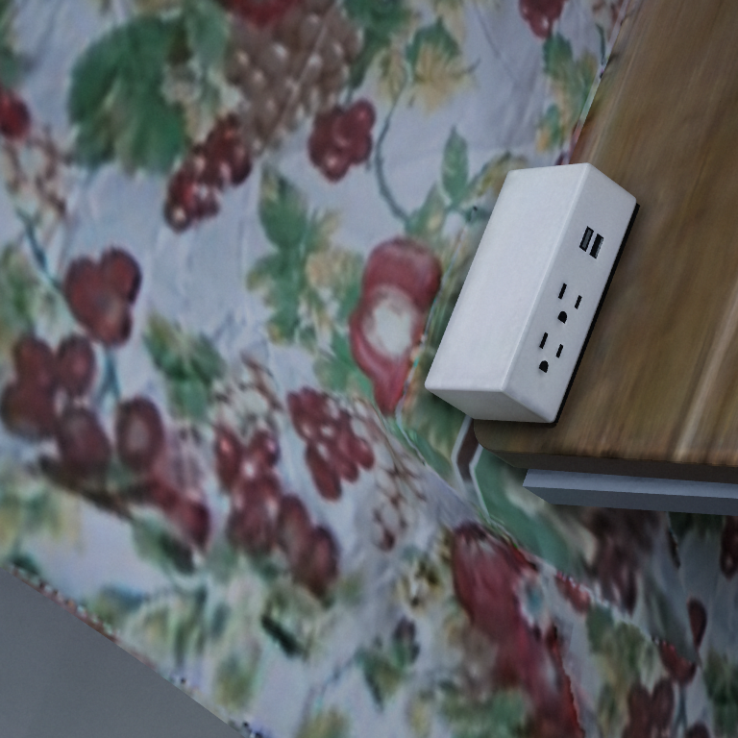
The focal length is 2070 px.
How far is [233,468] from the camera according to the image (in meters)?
1.015

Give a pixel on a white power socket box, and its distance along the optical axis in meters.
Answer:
(533, 304), 1.122 meters

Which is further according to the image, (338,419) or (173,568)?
(338,419)

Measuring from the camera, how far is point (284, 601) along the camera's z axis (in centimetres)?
101.8

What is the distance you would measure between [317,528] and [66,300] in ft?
0.567

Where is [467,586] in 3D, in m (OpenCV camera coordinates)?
(0.053, 0.116, 1.110)

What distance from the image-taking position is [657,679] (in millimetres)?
1221

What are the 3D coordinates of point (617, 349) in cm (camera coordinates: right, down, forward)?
(13.5, -1.1, 112.6)

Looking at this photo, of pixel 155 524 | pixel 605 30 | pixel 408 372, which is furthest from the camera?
pixel 605 30

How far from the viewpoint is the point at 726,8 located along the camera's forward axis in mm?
1195

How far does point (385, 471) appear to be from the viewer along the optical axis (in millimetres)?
1096

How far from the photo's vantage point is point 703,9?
1211 millimetres

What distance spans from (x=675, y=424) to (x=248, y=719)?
0.871 ft

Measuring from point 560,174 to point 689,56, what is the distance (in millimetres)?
115

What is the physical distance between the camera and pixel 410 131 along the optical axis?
1158mm

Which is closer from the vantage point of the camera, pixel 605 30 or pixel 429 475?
pixel 429 475

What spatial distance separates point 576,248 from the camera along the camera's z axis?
1.138 m

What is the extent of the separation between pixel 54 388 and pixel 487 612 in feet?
0.949
